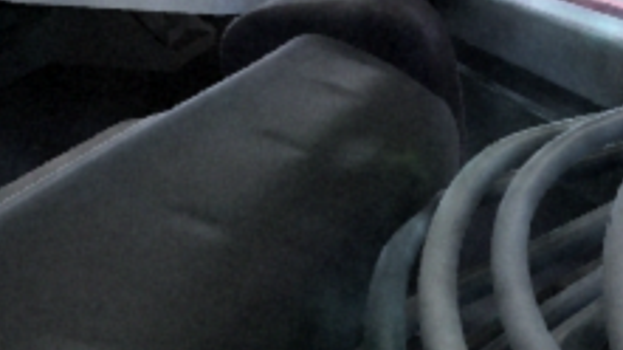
> Can you tell how far the surface at (384, 35) is from the camera in mm? Digits only.
147
> Using depth, how far is the surface at (480, 142) from the surface at (207, 153) in mm? Digits only.
130
> What depth does the camera see the surface at (393, 117) at in mm? Digits only.
131
